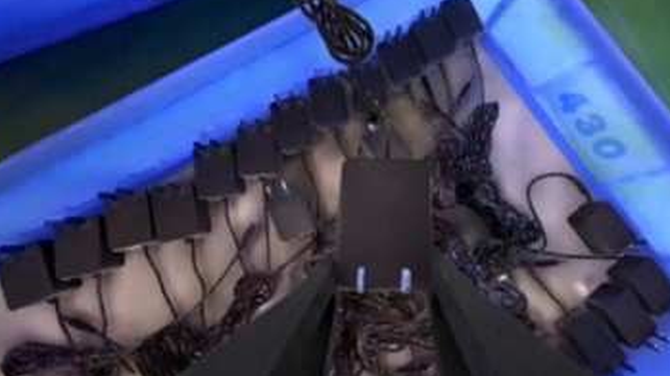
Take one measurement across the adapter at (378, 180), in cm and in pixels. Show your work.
Physical size ≈ 3.2 cm
Endpoints: (339, 180), (429, 182)
Size in the image = sqrt((429 - 339)^2 + (182 - 180)^2) = 90 px
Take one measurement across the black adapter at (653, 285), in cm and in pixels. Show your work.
Physical size ≈ 3.7 cm
Endpoints: (637, 300), (665, 275)
Size in the image = sqrt((665 - 637)^2 + (300 - 275)^2) = 38 px
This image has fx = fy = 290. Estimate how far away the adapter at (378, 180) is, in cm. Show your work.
Depth = focal length * physical size / size in the image = 290 * 3.2 / 90 = 10.3 cm
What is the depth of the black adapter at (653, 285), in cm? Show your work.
Depth = focal length * physical size / size in the image = 290 * 3.7 / 38 = 28.2 cm
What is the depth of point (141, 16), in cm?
30.2
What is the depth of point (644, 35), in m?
0.361
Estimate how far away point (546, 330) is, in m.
0.284
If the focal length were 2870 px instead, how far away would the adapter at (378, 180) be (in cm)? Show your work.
Depth = focal length * physical size / size in the image = 2870 * 3.2 / 90 = 102.0 cm
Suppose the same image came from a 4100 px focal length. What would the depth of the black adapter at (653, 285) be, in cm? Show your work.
Depth = focal length * physical size / size in the image = 4100 * 3.7 / 38 = 399.2 cm
